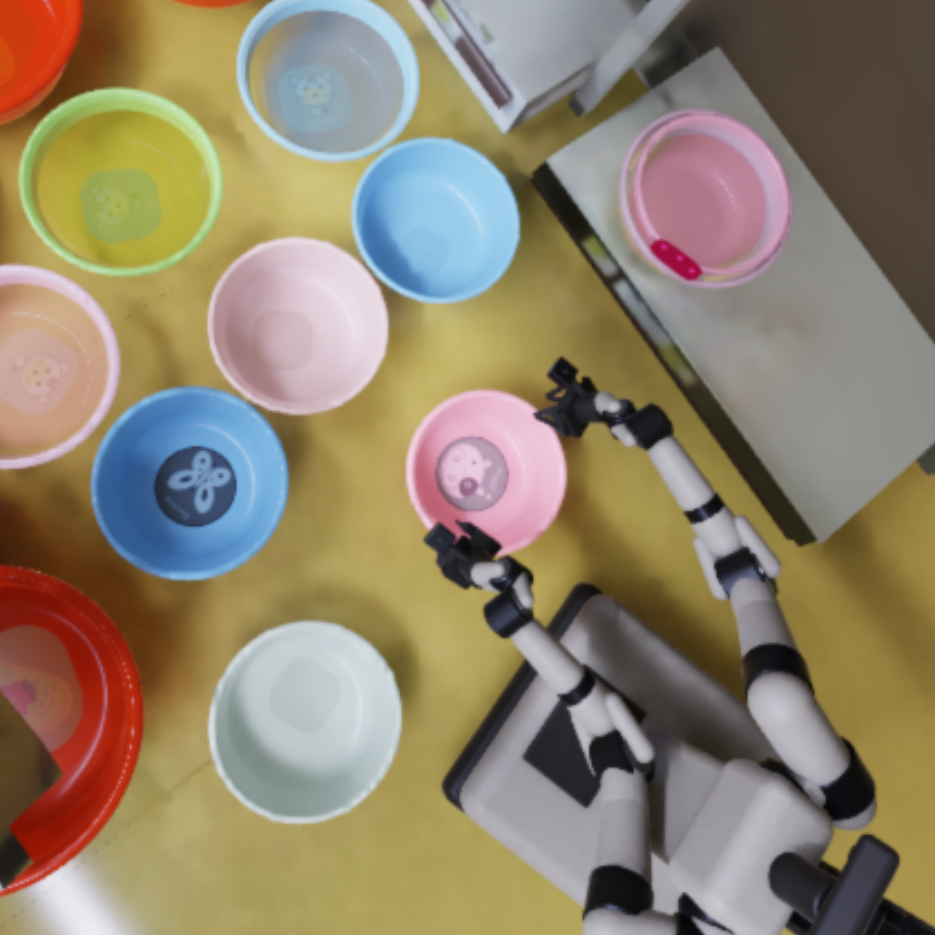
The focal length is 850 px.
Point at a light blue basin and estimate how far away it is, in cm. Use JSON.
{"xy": [449, 195], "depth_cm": 186.5}
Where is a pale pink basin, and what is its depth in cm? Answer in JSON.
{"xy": [317, 311], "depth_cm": 177.5}
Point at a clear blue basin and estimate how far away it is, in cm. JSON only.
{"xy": [331, 65], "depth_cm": 186.3}
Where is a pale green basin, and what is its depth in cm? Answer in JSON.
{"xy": [286, 757], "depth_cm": 163.1}
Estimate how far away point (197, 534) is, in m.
1.663
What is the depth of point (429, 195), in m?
1.859
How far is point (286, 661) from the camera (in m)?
1.657
